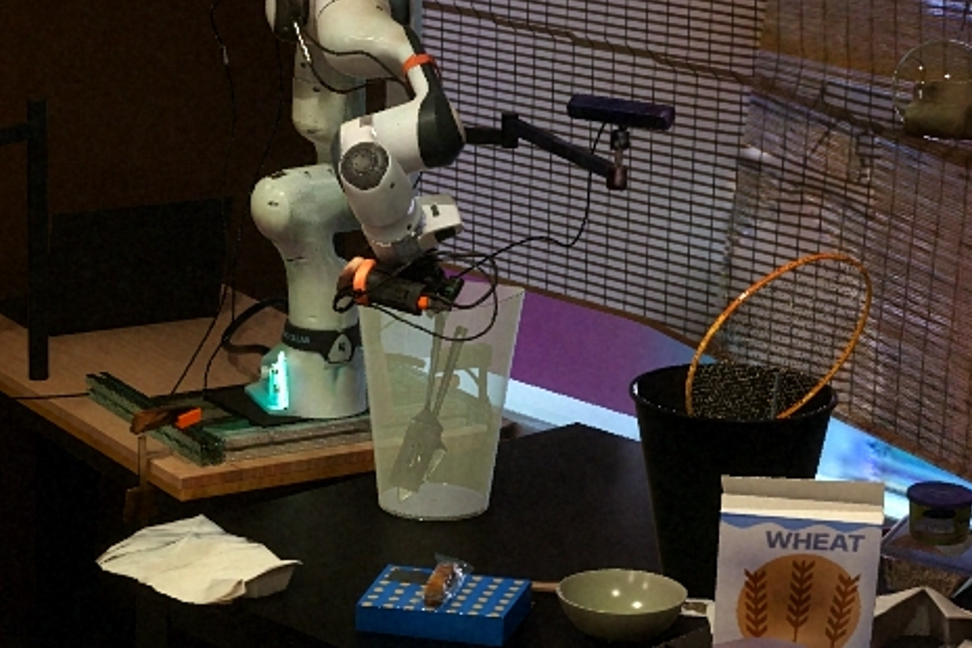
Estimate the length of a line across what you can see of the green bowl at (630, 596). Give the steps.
Actual span ≈ 15.0 cm
Opposite edges: (562, 606), (681, 606)
Span in the image = 681 - 562 = 119 px
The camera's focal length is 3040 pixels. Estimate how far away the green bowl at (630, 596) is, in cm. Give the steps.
Distance from the camera = focal length × actual span / span in the image = 3040 × 15.0 / 119 = 383.2 cm
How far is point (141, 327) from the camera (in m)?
5.356
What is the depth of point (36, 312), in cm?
497.9
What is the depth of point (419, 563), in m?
4.136
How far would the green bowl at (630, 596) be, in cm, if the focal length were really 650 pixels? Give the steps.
Distance from the camera = focal length × actual span / span in the image = 650 × 15.0 / 119 = 81.9 cm
